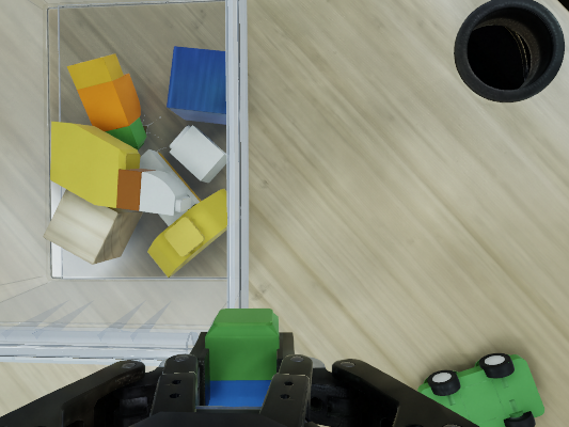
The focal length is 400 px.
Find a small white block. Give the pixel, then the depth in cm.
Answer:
[194, 146], 35.2 cm

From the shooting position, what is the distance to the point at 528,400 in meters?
0.355

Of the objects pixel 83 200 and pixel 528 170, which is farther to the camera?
pixel 528 170

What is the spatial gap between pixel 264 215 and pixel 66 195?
174mm

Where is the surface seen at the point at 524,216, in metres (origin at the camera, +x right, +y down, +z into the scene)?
(0.218, 0.002, 0.374)

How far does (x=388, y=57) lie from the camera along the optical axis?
0.377m

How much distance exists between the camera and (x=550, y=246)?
0.374 m

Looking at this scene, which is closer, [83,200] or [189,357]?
[189,357]

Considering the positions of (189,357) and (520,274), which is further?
(520,274)

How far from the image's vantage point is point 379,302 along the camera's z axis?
0.382m

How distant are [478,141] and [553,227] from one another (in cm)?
10.3

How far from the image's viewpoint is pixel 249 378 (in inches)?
6.80

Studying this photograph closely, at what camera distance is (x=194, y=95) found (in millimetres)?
332

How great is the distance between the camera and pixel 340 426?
14.4 centimetres

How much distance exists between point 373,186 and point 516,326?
182 millimetres

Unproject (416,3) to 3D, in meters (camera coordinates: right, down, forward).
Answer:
(0.121, -0.193, 0.375)

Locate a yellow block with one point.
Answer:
(92, 178)

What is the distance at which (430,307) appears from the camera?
0.380 m

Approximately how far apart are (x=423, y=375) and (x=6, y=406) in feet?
1.374
